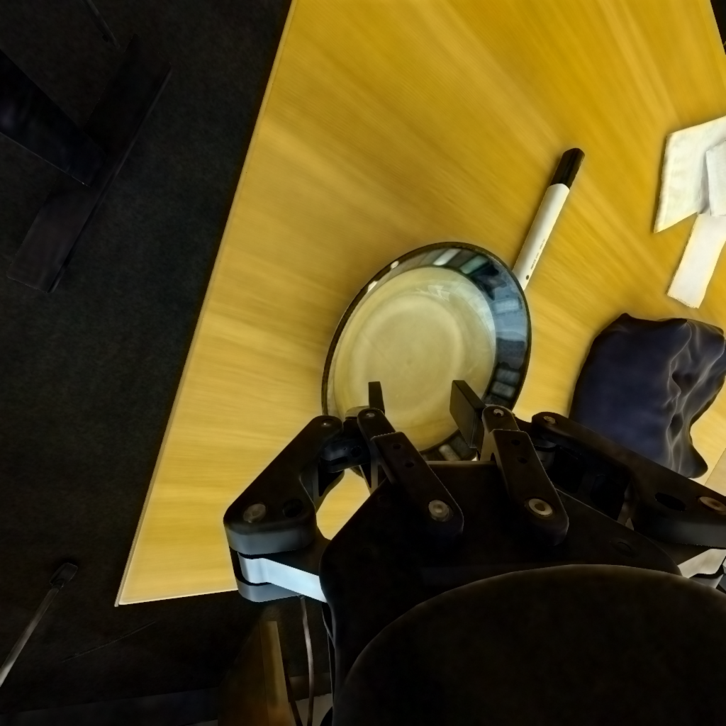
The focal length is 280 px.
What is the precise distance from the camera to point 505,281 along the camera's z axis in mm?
232

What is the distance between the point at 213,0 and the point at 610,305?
108.4 centimetres

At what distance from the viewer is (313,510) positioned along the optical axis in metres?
0.077

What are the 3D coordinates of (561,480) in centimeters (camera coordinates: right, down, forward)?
(8.1, 4.8, 11.6)

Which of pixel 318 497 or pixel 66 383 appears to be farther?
pixel 66 383

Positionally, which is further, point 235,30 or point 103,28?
point 235,30

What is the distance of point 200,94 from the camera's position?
70.7 cm

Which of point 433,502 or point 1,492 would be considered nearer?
point 433,502

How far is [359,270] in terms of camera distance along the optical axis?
23.7 centimetres

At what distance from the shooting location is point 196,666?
1.170m

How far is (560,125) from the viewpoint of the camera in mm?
284

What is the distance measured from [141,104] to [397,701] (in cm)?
94.9

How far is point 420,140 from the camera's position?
0.229 metres

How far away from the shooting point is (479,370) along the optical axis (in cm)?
28.9

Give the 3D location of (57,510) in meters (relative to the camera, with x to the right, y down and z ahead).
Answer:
(-0.882, 0.426, 0.819)

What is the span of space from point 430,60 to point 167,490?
1.270 feet

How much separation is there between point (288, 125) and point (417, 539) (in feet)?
0.797
